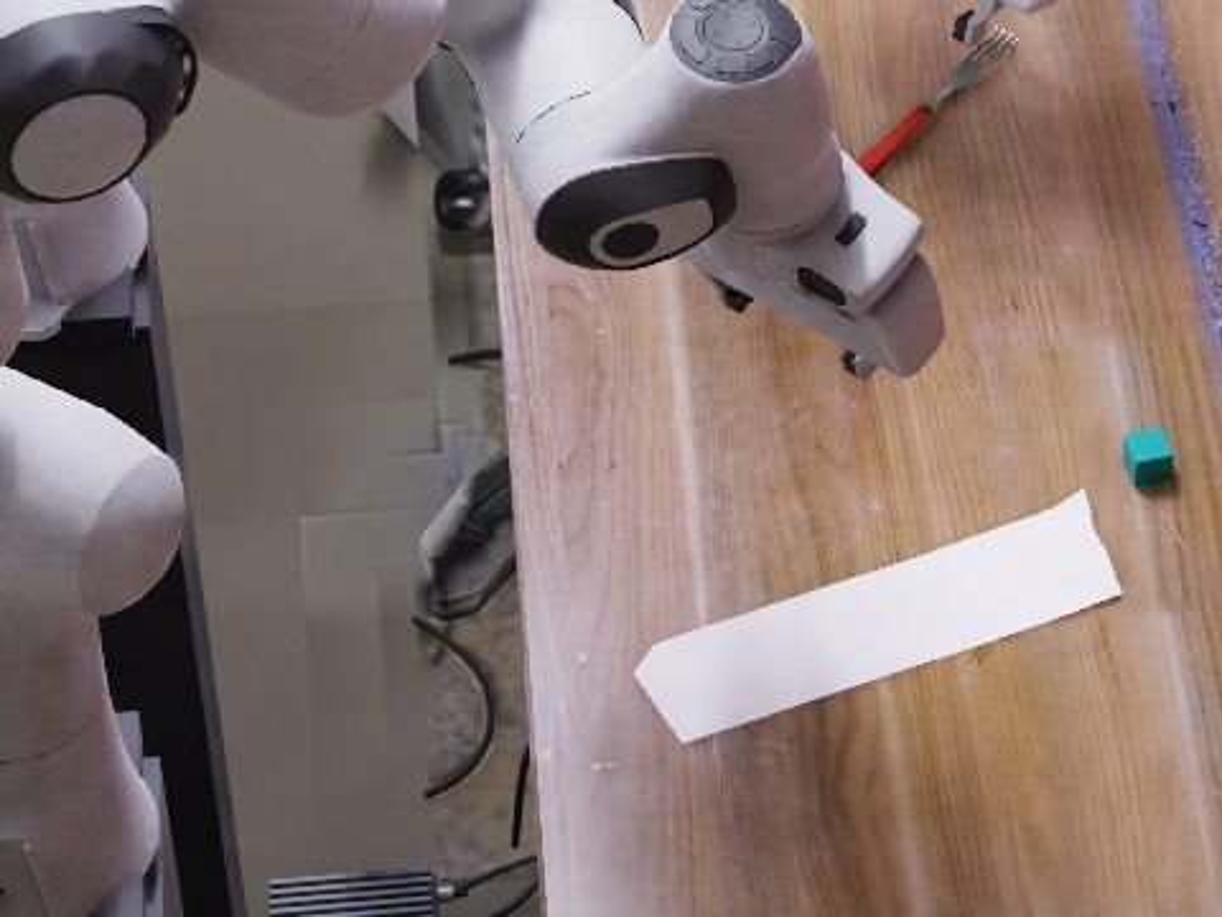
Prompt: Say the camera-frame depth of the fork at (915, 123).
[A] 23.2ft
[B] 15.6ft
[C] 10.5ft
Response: [C] 10.5ft

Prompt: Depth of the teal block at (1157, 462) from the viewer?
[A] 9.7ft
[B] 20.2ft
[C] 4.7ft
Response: [A] 9.7ft

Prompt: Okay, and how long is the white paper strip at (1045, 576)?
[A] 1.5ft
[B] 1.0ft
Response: [B] 1.0ft

